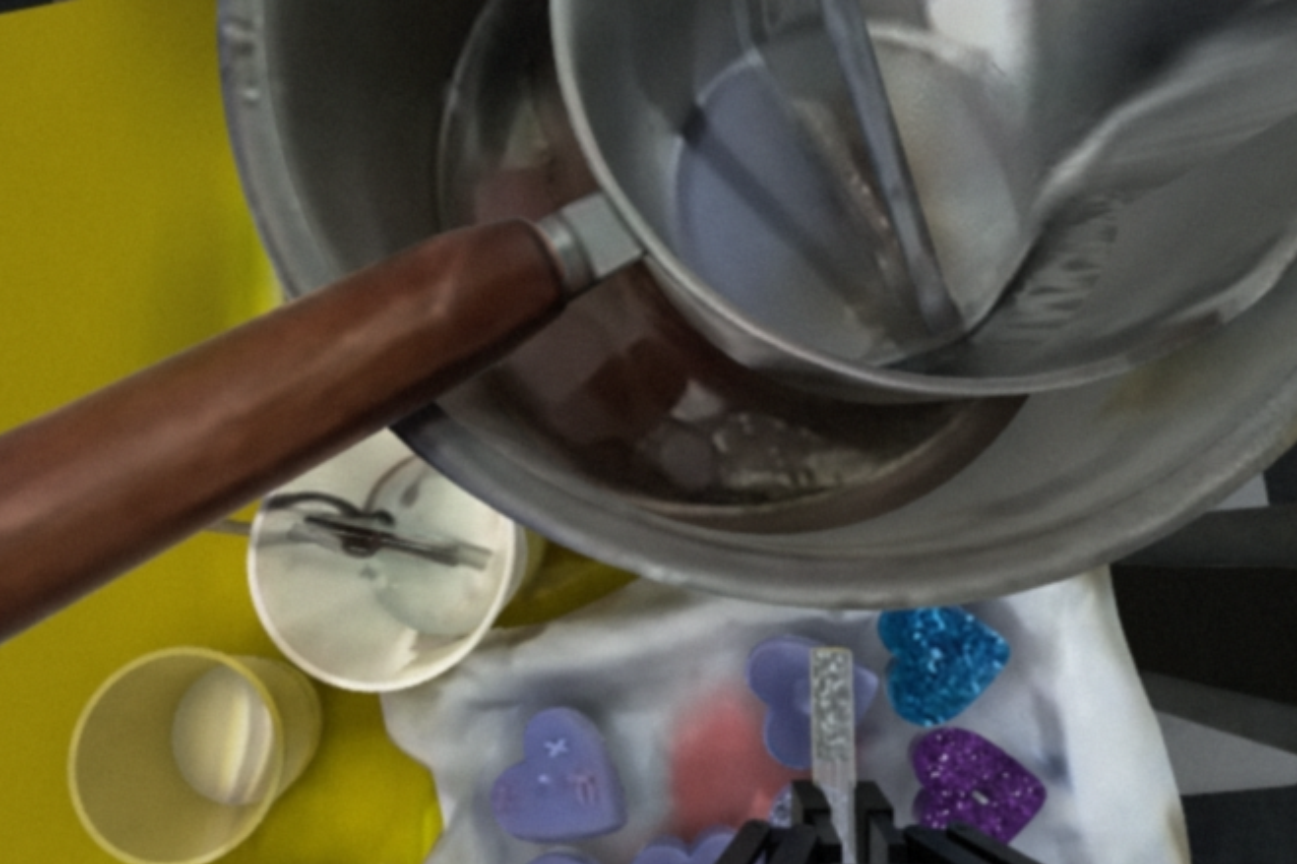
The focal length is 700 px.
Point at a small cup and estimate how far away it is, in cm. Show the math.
Location: (138, 746)
Opposite edges: (106, 679), (265, 814)
Span in pixels = sqrt((265 - 106)^2 + (814 - 679)^2) = 209 px
Real span ≈ 5.6 cm
Distance from the camera = focal length * real span / span in pixels = 700 * 5.6 / 209 = 18.8 cm
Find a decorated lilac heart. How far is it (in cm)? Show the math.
Location: (561, 807)
Opposite edges: (536, 714), (568, 842)
Span in pixels = sqrt((568 - 536)^2 + (842 - 714)^2) = 132 px
Real span ≈ 3.6 cm
Distance from the camera = focal length * real span / span in pixels = 700 * 3.6 / 132 = 19.1 cm
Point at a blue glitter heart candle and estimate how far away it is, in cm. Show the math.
Location: (937, 668)
Opposite edges: (884, 670), (1007, 660)
Span in pixels = sqrt((1007 - 884)^2 + (670 - 660)^2) = 123 px
Real span ≈ 3.5 cm
Distance from the camera = focal length * real span / span in pixels = 700 * 3.5 / 123 = 19.9 cm
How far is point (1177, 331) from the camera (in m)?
0.088
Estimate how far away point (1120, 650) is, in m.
0.202
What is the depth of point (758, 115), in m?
0.150
